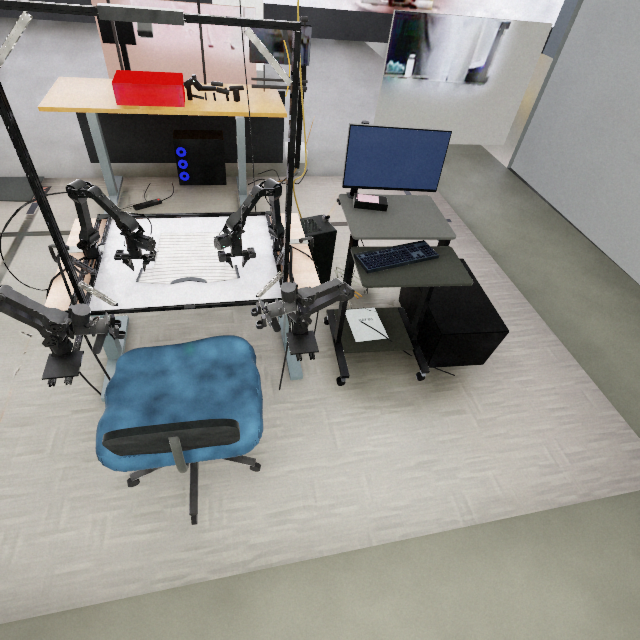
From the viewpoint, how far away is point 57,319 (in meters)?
1.465

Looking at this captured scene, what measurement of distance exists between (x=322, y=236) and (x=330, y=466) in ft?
4.897

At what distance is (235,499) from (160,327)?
129.5 cm

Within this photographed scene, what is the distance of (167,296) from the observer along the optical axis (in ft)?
6.262

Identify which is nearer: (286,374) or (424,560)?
(424,560)

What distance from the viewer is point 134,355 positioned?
76.44 inches

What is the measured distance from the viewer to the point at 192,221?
2361 millimetres

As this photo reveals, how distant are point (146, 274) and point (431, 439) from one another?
69.75 inches

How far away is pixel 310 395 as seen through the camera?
8.273 feet

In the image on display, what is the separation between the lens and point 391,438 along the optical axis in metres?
2.368

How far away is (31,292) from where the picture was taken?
9.529 feet

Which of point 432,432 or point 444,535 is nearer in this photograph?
point 444,535

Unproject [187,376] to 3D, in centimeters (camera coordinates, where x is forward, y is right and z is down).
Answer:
(188.2, -59.9, 25.6)

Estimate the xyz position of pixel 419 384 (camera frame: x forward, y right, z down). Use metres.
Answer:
(2.663, 0.637, 0.413)

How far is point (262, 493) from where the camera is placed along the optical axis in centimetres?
207.8

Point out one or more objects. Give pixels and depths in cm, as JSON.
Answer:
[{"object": "keyboard", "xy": [413, 255], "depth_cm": 217.9}, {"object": "small black box", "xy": [379, 201], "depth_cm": 235.3}]

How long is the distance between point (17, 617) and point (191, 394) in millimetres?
1072
